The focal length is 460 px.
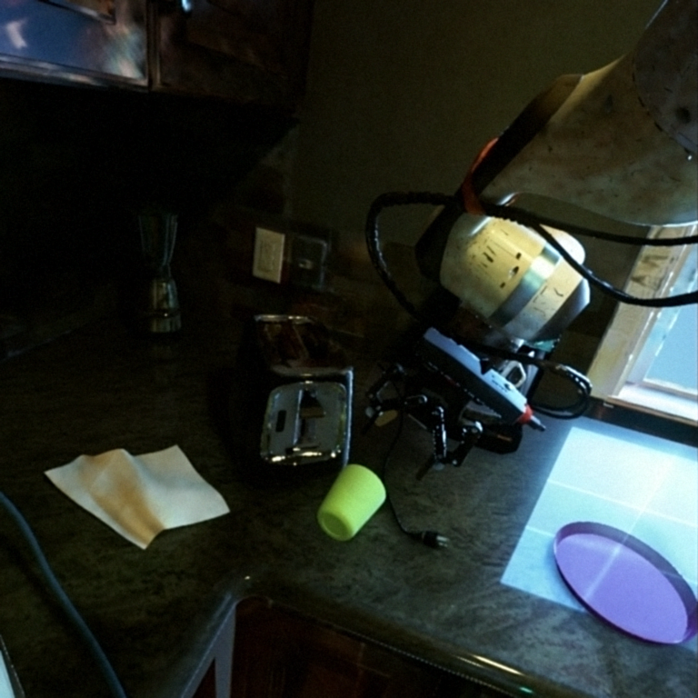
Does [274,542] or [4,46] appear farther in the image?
[274,542]

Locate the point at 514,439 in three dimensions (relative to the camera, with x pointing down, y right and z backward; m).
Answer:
(0.168, 0.309, -0.856)

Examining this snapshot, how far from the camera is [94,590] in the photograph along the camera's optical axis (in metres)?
0.520

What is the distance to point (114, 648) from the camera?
0.471m

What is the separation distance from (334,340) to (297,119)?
0.521 m

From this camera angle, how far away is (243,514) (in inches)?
25.51

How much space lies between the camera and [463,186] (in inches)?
15.00

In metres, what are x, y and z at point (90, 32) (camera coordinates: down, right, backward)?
(-0.291, -0.238, -0.423)

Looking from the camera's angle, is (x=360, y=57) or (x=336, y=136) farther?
(x=336, y=136)

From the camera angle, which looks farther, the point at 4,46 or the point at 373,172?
the point at 373,172

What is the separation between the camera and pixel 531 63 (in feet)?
2.707

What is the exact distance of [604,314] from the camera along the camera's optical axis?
94.9 cm

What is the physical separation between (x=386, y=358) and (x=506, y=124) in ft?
1.828

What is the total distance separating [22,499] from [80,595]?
0.607 feet

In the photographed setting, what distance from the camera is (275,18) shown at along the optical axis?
732 millimetres

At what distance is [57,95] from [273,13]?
1.450ft

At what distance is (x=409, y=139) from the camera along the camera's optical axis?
0.930m
